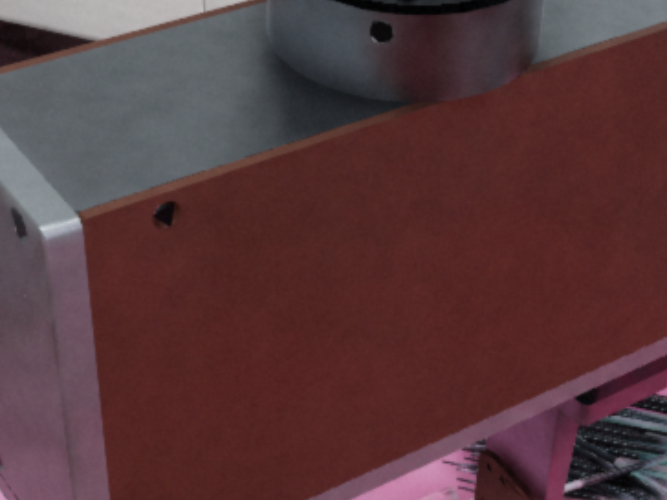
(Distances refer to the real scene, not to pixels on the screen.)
distance from pixel x=488, y=206 to pixel x=557, y=86 ... 2.3 centimeters.
farther item, pixel x=85, y=28 vs pixel x=488, y=206 ... Pixel x=85, y=28.
camera distance pixel x=497, y=321 minus pixel x=323, y=198 ... 4.2 centimeters.
3D distance between pixel x=244, y=193 and pixel x=497, y=321 ... 7.1 centimeters.
pixel x=515, y=85 camera range ... 25.6 centimeters.
Distance (pixel x=515, y=85, pixel x=85, y=28) ... 134.4 centimeters.
